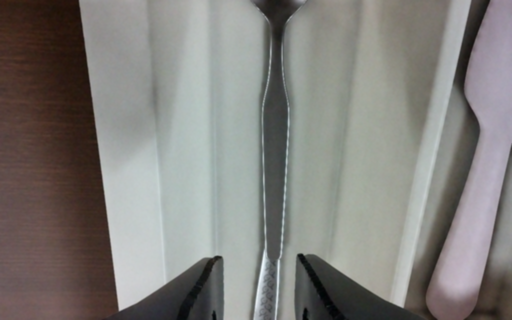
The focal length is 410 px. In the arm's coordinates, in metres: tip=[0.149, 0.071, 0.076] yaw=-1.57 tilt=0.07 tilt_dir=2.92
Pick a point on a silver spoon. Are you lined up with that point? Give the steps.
Silver spoon: at (273, 95)
Where the gripper would land: (260, 156)
Offset right in the image ≈ 0.004 m
Offset up in the image ≈ 0.026 m
Image right, in the arm's axes = (cos(yaw), sin(yaw)) = (cos(-1.57), sin(-1.57)) = (0.001, -1.000)
Image up, in the arm's axes = (-sin(yaw), cos(yaw)) = (1.000, 0.001)
Move = offset right × image right + offset up × image up = 0.004 × (0.001, -1.000) + 0.026 × (1.000, 0.001) = (0.026, -0.004) m
Goal = tip + move = (0.149, 0.071) + (0.026, -0.004) = (0.175, 0.067) m
Distance to move = √(0.026² + (-0.004)²) = 0.026 m
Lined up (within 0.02 m)? 0.026 ≥ 0.02, so no
